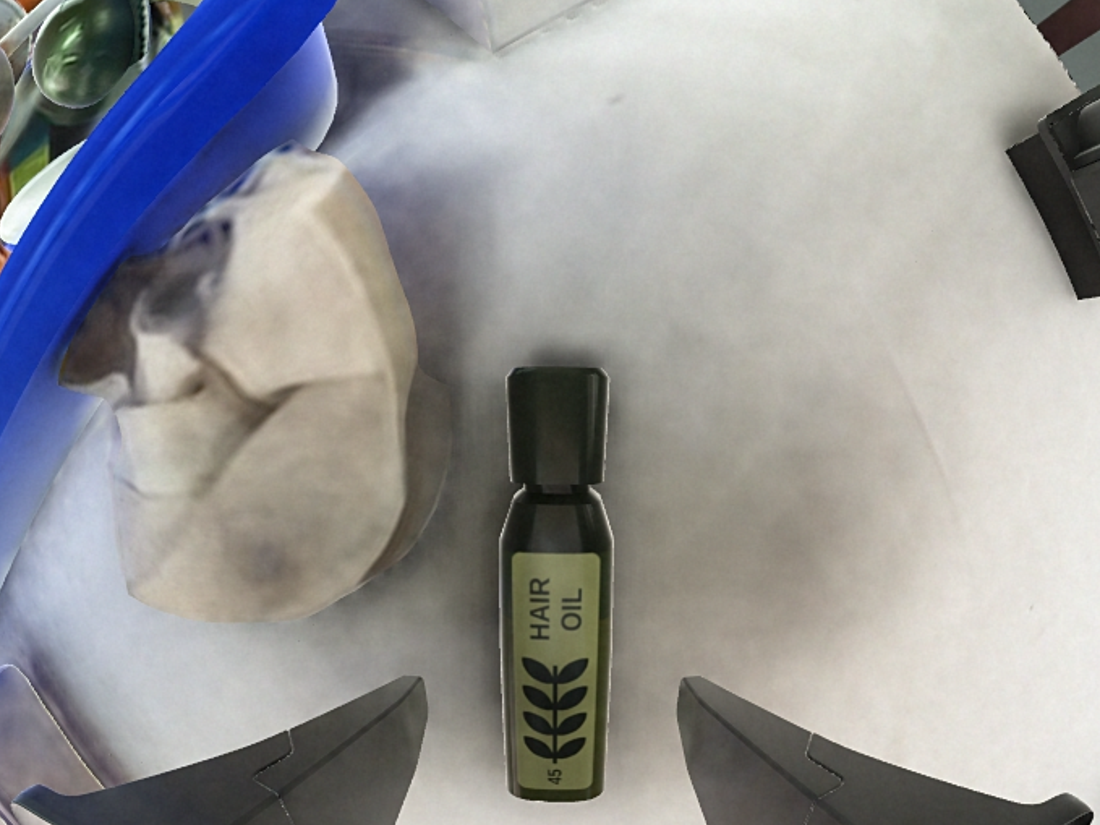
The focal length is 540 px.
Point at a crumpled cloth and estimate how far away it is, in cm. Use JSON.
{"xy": [345, 448], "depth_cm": 9.9}
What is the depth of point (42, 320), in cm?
6.3
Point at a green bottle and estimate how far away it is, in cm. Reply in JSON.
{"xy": [574, 616], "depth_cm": 11.6}
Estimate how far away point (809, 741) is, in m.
0.064
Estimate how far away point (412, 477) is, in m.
0.112
